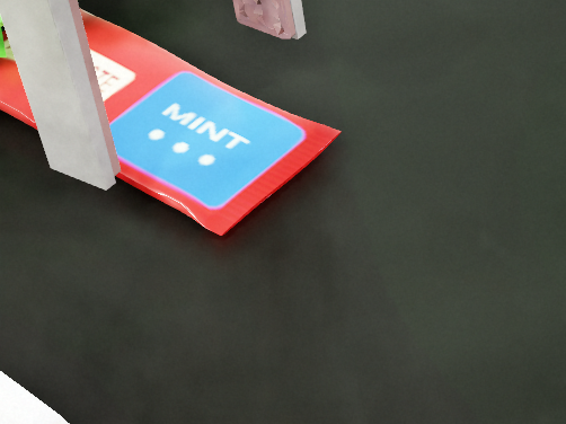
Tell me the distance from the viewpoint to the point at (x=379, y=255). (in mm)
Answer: Roughly 555 mm.
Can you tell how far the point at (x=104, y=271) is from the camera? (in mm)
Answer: Roughly 557 mm.
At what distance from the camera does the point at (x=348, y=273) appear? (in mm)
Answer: Roughly 551 mm.
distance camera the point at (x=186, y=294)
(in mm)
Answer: Roughly 549 mm.
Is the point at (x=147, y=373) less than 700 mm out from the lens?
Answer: Yes.
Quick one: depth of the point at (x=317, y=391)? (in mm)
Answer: Roughly 522 mm.
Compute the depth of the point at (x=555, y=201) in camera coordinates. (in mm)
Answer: Roughly 567 mm.
